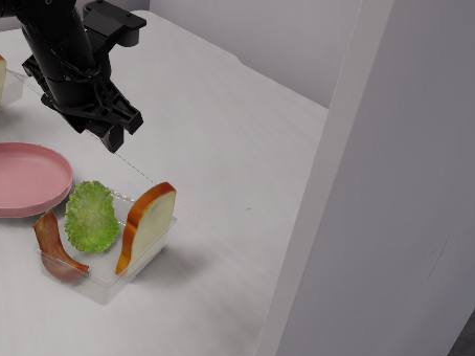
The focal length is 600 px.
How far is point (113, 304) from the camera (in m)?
0.861
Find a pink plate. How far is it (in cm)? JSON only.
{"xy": [5, 164], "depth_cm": 110.7}
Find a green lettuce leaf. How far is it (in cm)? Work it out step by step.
Position in the image: (97, 223)
Edges: (82, 183), (97, 252)
Apparent span = sqrt((97 - 82)**2 + (252 - 183)**2) = 71 px
Actual span ~ 11.0 cm
Depth = focal length * actual span / apparent span = 600 * 11.0 / 71 = 93.0 cm
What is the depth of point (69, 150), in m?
1.182
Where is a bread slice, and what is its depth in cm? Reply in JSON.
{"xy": [149, 225], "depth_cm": 87.0}
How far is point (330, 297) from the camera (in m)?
0.686
